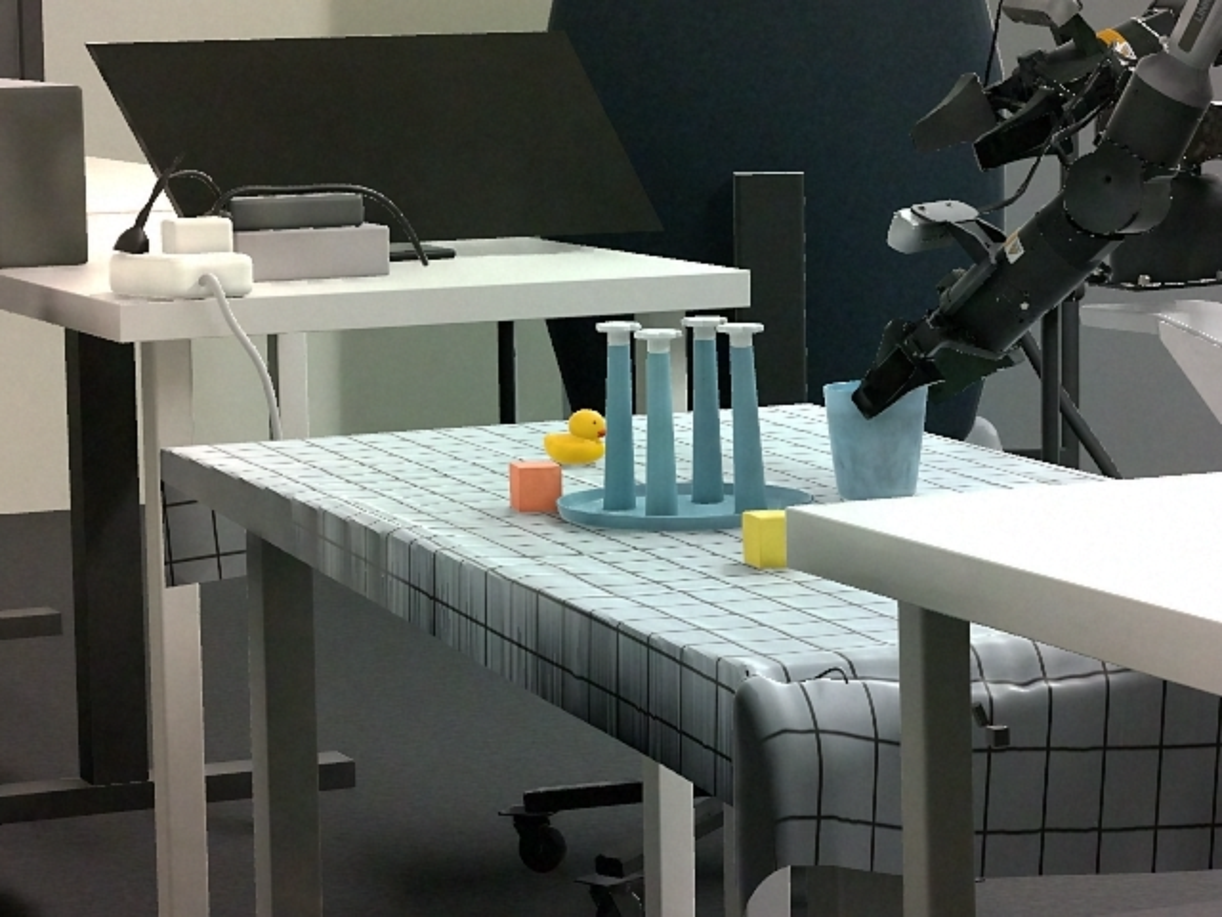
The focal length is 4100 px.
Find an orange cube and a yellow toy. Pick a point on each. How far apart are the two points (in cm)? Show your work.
Orange cube: pixel (547, 484), depth ~ 294.9 cm
Yellow toy: pixel (562, 447), depth ~ 321.0 cm
Gap in the image plane ~ 2.8 cm
Depth gap = 321.0 - 294.9 = 26.1 cm
Total distance = sqrt(gap in the image plane**2 + depth gap**2) = sqrt(2.8**2 + 26.1**2) = 26.2 cm
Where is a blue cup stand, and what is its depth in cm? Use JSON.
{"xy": [653, 499], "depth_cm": 286.9}
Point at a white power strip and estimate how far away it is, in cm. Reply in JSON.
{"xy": [134, 260], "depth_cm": 358.1}
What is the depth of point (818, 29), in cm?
407.5
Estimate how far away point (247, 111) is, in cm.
389.2
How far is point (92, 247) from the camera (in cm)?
421.1
